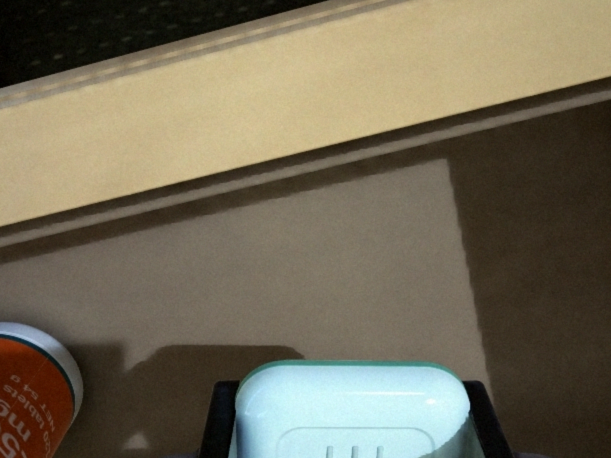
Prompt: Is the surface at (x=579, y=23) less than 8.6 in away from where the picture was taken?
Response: yes

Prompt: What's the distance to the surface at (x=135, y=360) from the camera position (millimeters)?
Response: about 246 mm

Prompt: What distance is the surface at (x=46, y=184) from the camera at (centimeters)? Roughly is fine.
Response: about 11 cm

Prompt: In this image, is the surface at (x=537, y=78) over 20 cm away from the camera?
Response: no

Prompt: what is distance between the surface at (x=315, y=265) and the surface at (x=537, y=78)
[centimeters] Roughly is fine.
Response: about 14 cm

